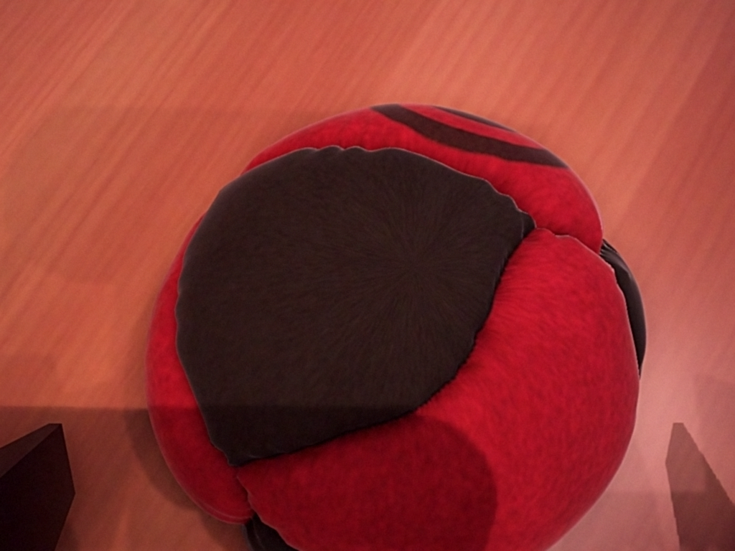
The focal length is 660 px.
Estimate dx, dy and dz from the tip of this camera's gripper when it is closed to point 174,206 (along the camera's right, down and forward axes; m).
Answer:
(-0.041, -0.035, 0.034)

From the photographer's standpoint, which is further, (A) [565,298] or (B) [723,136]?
(B) [723,136]

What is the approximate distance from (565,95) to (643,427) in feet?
0.19

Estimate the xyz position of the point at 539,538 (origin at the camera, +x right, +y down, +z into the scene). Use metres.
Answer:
(0.018, 0.028, 0.070)

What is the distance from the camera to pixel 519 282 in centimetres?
6.4

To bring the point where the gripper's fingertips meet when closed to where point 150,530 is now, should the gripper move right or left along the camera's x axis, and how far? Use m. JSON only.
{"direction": "left", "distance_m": 0.041}

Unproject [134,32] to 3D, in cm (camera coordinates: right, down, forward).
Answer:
(-4.2, -4.4, 12.0)

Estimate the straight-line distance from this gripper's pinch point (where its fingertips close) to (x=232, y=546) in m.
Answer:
0.04

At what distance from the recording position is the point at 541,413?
6.3cm

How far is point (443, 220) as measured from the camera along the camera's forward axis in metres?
0.06

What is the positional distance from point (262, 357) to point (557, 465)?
0.03m

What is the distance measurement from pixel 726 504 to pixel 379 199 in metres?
0.08

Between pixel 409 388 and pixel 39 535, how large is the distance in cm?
4.4

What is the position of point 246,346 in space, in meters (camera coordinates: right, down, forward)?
(-0.012, 0.007, 0.064)

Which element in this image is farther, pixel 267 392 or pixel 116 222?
pixel 116 222

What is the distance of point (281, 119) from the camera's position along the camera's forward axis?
11.6 cm

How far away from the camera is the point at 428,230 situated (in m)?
0.06

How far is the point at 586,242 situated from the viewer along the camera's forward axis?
7.3 centimetres

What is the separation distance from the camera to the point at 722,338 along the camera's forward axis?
4.24 inches

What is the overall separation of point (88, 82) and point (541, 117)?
0.264 ft

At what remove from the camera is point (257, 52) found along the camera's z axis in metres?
0.12

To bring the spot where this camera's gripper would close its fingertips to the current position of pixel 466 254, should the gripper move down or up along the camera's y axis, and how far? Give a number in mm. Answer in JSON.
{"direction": "up", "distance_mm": 25}

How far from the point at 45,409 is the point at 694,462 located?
0.10 metres

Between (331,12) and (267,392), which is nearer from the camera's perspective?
(267,392)

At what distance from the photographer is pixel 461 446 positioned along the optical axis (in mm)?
61
